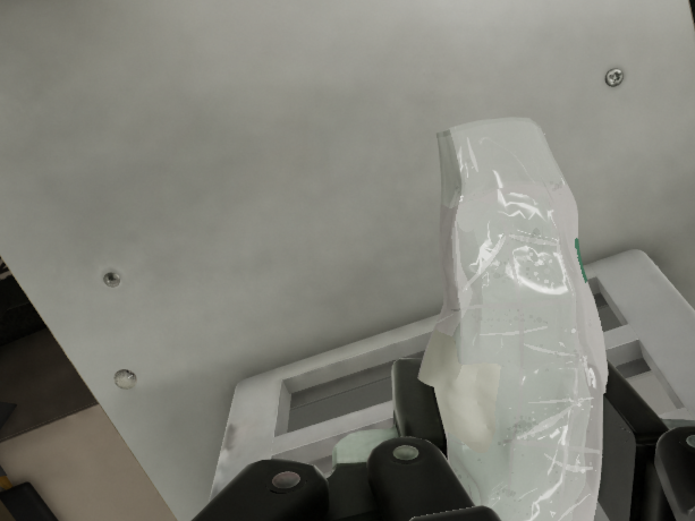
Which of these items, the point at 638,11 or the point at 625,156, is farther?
the point at 625,156

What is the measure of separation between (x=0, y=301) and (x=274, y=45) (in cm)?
101.9

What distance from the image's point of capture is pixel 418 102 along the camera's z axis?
12.31 inches

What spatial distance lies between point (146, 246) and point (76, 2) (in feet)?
0.325

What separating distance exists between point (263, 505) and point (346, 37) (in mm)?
228

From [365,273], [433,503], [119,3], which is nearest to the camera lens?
[433,503]

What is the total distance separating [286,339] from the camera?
356 millimetres

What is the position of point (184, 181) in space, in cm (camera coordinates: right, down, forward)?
(-6.7, -3.2, 32.6)

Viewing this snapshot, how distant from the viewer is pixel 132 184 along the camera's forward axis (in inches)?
12.85

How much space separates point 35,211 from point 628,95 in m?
0.245

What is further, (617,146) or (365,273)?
(365,273)

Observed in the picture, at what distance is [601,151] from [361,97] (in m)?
0.100

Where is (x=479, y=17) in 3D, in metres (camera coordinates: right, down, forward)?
(0.050, -0.092, 0.300)

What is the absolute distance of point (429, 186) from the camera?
0.327 metres

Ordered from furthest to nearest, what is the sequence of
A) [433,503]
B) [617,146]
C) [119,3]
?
[617,146], [119,3], [433,503]

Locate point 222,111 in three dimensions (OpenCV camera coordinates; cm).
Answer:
(-4.9, -5.9, 31.4)

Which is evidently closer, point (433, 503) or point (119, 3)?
point (433, 503)

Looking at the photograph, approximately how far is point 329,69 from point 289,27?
2.1cm

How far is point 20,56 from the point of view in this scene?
1.003 feet

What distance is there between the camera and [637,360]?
28.8 cm

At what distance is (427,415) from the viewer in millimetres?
137

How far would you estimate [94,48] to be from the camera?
0.999ft

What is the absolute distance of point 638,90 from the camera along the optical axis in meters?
0.311
